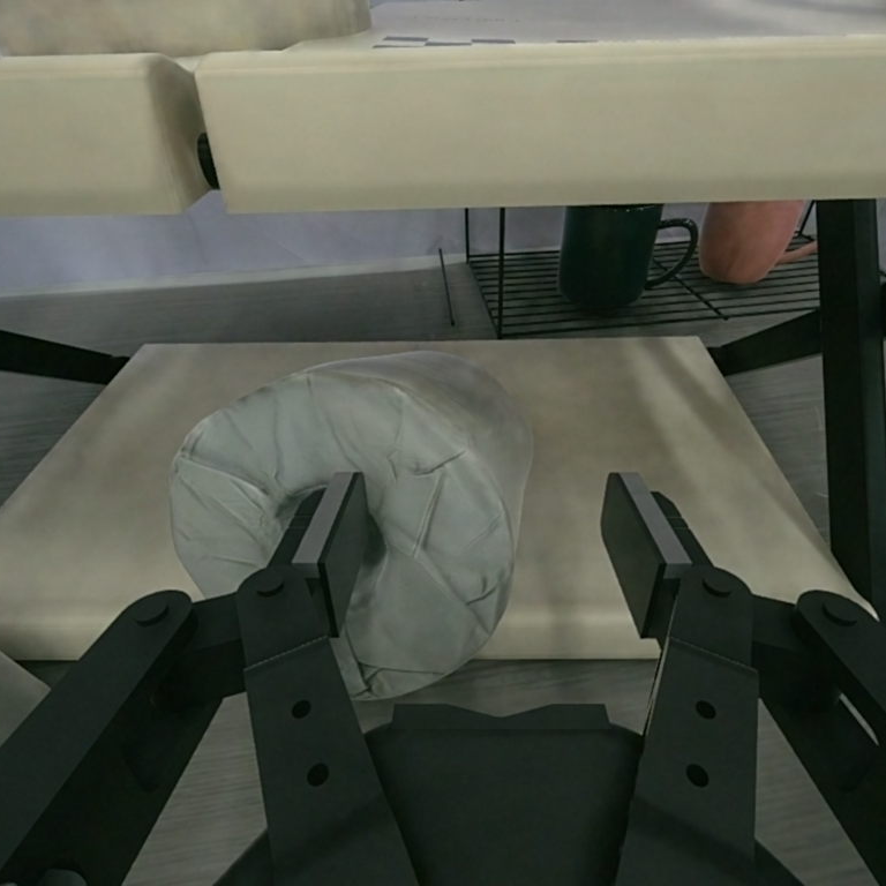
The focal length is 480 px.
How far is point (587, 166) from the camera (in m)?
0.084
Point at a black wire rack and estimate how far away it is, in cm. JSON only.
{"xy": [500, 286], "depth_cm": 38.9}
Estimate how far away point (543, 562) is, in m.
0.248
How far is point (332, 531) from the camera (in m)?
0.104
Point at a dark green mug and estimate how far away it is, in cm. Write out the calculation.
Location: (592, 235)
Edge pixels: (559, 255), (693, 255)
Size in pixels = 693 - 559 = 134 px
Actual size ≈ 11.6 cm
Depth = focal length × actual size / size in pixels = 480 × 11.6 / 134 = 41.6 cm
